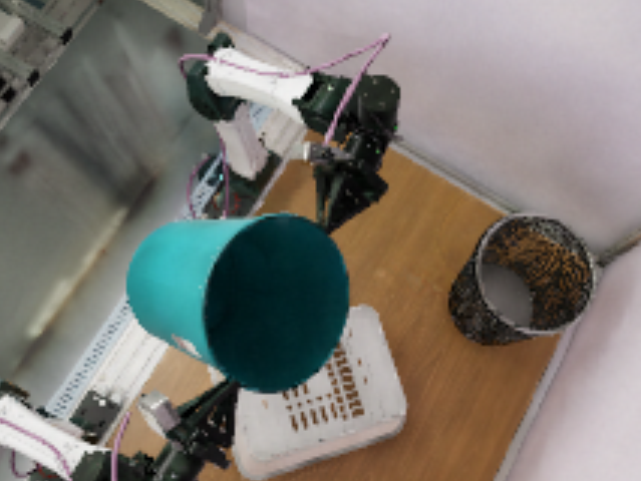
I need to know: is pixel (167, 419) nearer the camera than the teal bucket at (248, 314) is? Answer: yep
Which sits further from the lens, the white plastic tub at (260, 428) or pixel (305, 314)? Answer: the white plastic tub at (260, 428)
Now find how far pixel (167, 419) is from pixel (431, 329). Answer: roughly 81 cm
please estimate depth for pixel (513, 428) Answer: roughly 158 cm
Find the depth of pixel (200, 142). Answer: roughly 171 cm
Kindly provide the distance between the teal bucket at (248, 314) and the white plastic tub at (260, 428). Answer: roughly 24 cm
